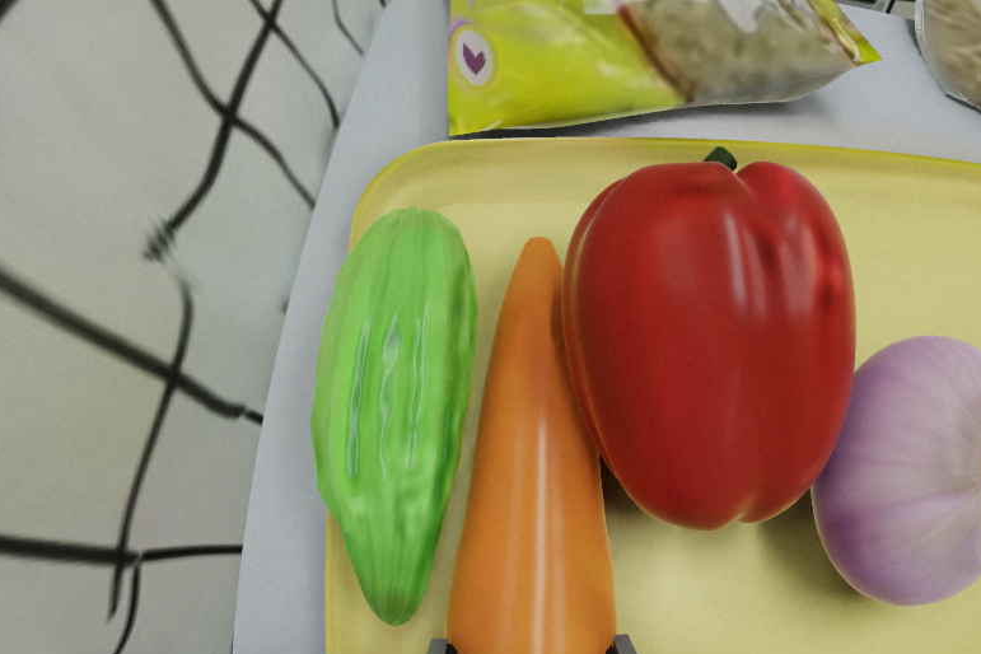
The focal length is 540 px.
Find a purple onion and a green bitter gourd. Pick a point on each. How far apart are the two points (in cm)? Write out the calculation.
Purple onion: pixel (914, 476), depth ≈ 9.7 cm
Green bitter gourd: pixel (388, 522), depth ≈ 12.3 cm
Offset in the image plane ≈ 12.8 cm
Depth offset = 12.3 - 9.7 = 2.6 cm
Distance = √(offset in the image plane² + depth offset²) = √(12.8² + 2.6²) = 13.1 cm
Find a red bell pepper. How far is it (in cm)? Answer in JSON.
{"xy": [734, 318], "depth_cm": 10.1}
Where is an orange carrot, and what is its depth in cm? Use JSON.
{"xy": [532, 592], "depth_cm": 11.3}
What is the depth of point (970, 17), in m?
0.211
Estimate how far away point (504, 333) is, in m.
0.160
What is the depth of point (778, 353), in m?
0.101
